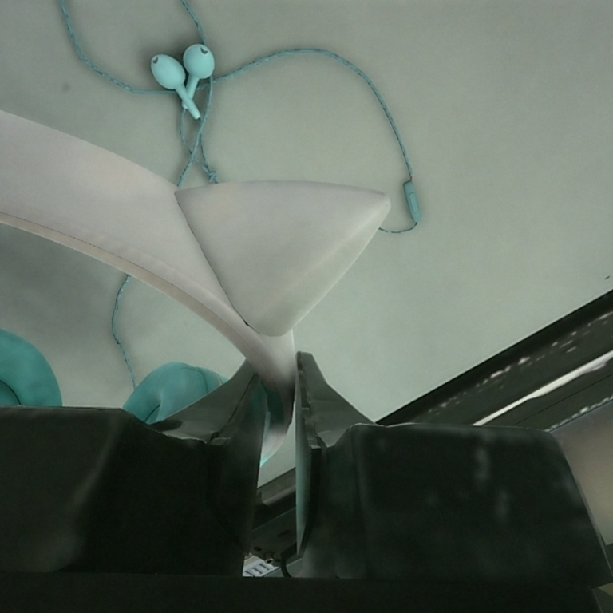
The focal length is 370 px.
Is the gap between the fingertips and the teal wired earphones smaller than 21cm? True or false?
Answer: true
